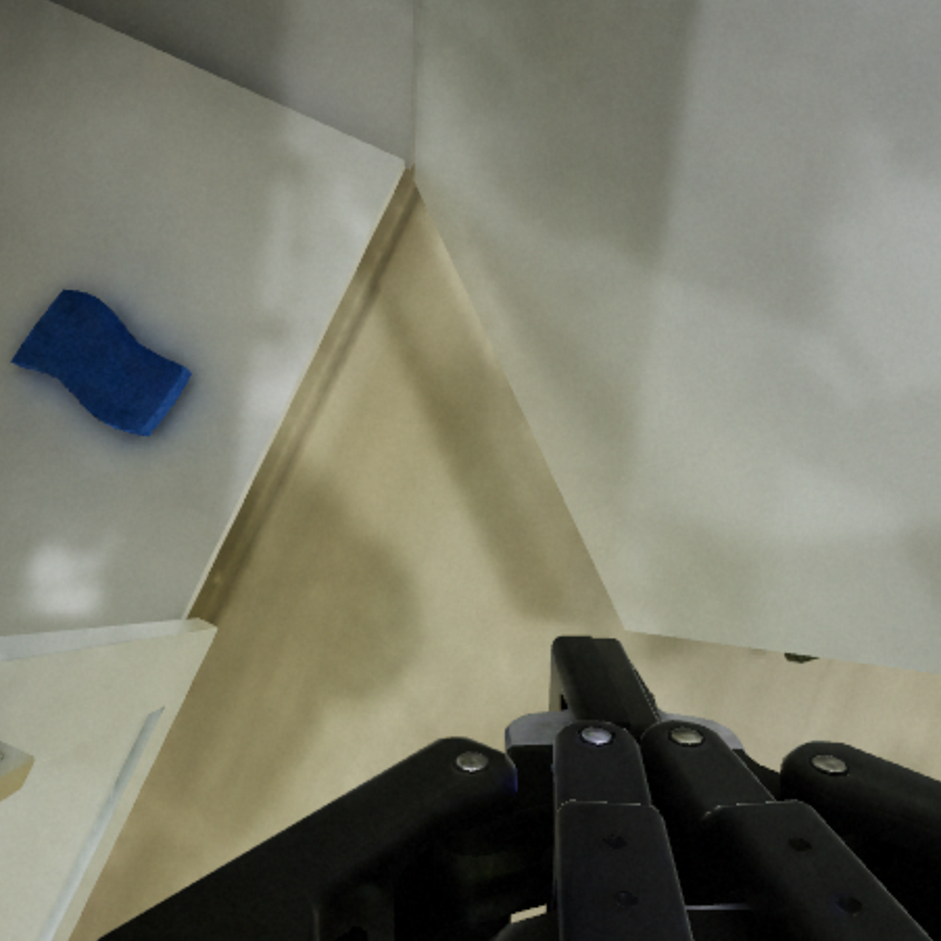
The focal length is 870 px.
* **the blue sponge at pixel (119, 364) measured width:** 6.6 centimeters
* **the blue sponge at pixel (119, 364) major axis length:** 11.8 centimeters
